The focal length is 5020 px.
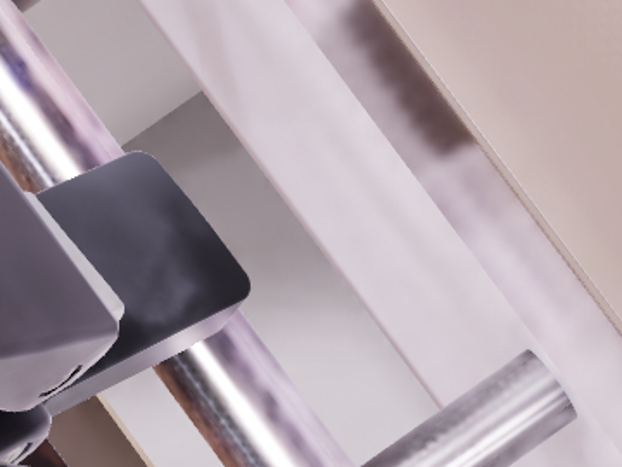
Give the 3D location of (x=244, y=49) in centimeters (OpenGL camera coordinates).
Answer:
(-0.8, 2.3, -61.6)

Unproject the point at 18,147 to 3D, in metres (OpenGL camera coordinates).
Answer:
(-0.033, 0.010, -0.573)

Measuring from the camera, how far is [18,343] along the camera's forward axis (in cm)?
47.6

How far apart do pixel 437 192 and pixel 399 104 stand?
14 mm

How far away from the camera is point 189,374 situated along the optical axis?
0.568 meters

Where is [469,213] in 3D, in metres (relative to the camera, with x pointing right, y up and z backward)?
(0.015, 0.002, -0.479)

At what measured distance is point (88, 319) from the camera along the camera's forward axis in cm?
49.3

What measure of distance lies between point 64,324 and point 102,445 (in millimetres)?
886

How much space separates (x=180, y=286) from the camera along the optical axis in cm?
54.3

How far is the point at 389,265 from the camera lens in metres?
0.621

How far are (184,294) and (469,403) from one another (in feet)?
0.143

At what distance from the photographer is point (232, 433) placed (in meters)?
0.566

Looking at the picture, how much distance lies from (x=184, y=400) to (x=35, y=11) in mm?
512

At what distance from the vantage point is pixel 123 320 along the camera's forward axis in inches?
21.09

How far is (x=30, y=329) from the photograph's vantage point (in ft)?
1.577

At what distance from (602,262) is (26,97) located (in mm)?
137

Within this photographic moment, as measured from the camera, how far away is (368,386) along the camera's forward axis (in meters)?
1.247
